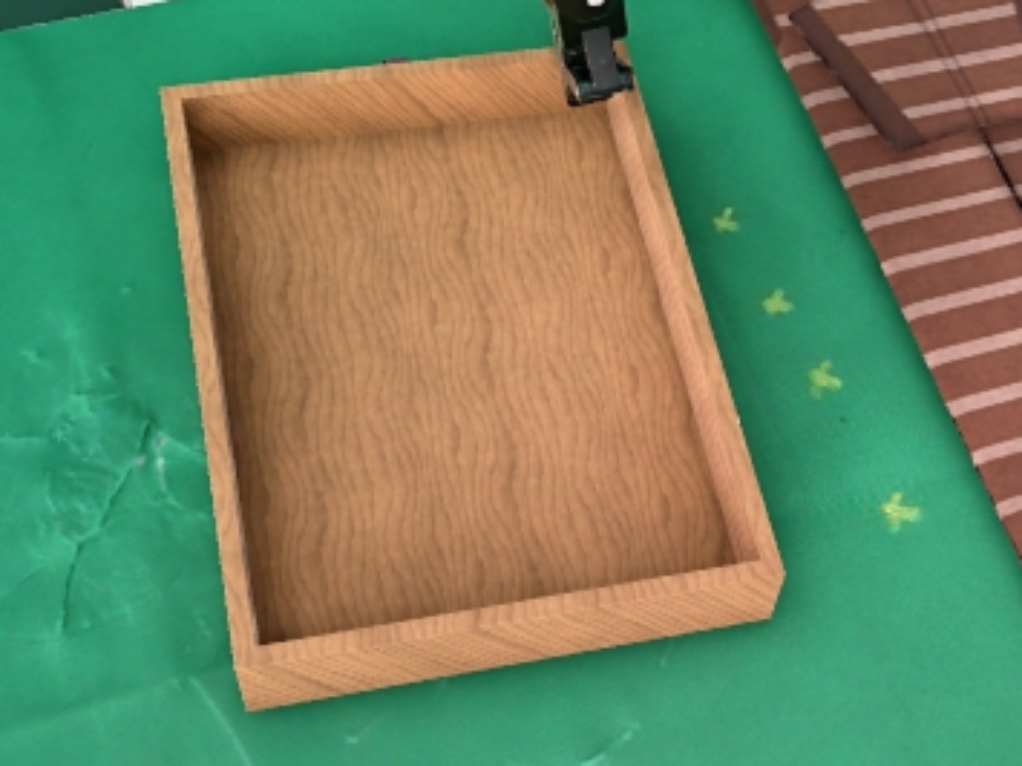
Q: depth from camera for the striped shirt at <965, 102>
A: Approximately 32.8 in
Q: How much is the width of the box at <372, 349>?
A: Approximately 8.2 in
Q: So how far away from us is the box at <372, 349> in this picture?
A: Approximately 28.9 in
